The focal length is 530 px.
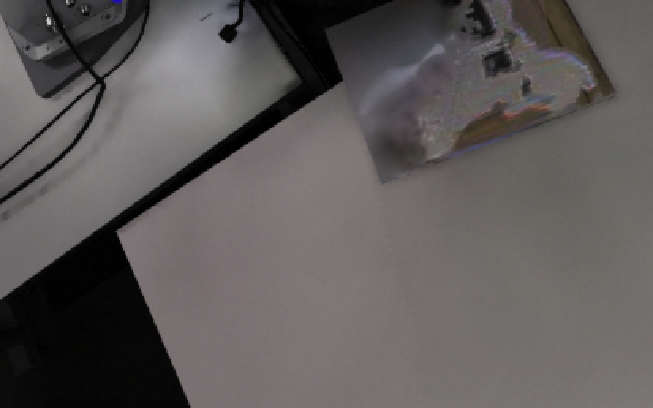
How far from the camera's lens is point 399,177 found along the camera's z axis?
665mm

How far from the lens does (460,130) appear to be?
2.121 feet

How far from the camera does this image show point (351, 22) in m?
0.68

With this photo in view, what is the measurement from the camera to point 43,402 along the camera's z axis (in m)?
1.60

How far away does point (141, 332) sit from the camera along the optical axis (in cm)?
154.4

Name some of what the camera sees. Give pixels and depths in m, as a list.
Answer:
- printed board [445,51]: 0.651 m

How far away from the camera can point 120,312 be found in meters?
1.56

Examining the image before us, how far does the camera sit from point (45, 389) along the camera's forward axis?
1605 millimetres
